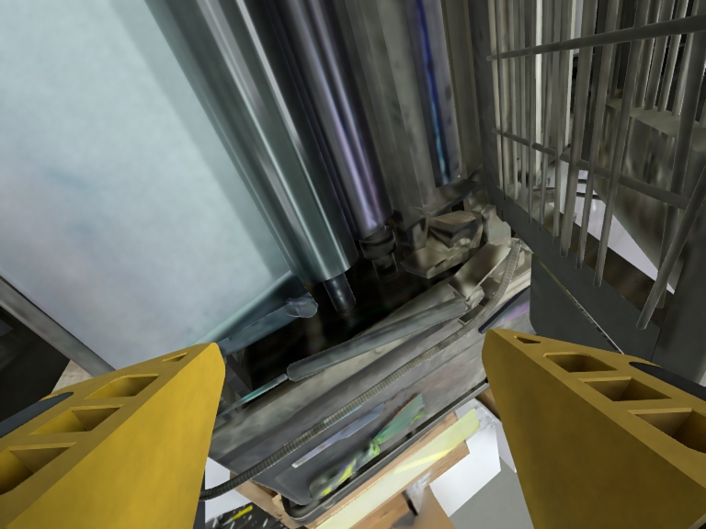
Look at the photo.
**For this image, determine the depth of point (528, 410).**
0.074 meters

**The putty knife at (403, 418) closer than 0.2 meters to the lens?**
no

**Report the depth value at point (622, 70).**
0.226 meters

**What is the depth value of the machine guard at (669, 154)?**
0.162 meters

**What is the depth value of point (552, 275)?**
0.211 meters

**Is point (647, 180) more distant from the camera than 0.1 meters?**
yes

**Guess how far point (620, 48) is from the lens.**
0.223 meters

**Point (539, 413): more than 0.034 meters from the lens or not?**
yes

